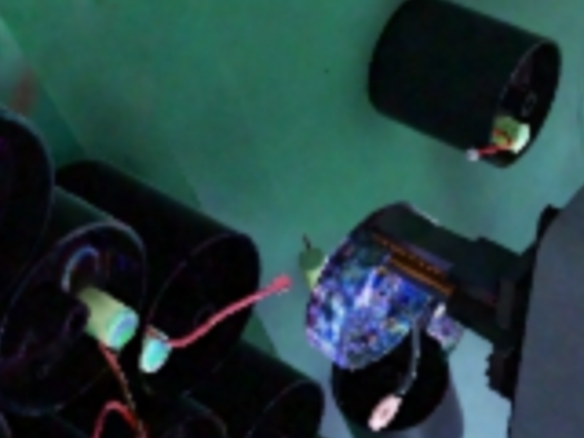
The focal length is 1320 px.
**Can you tell me whether the black case seen at [67, 330] or the speckled round disc seen at [355, 279] is closer to the camera?
(A) the speckled round disc
(B) the black case**
(B)

**am i right that pixel [52, 9] is further from camera than pixel [483, 23]
(A) Yes
(B) No**
(B)

**I want to know how far pixel [5, 206] is from the camera.
(A) 43.4 cm
(B) 69.8 cm**
(A)

**Please give distance of the black case seen at [67, 330] from the speckled round disc seen at [355, 279].
(A) 27.1 cm
(B) 57.1 cm
(C) 120.4 cm
(D) 12.9 cm**
(D)

**Tell me which of pixel [542, 82] and pixel [571, 366] sits nearer to the lens.
(A) pixel [571, 366]
(B) pixel [542, 82]**
(A)

**Could you tell me how far apart pixel [5, 206] and pixel [82, 282] really are?
(A) 3.1 cm
(B) 24.5 cm
(C) 12.3 cm
(D) 6.2 cm**
(D)

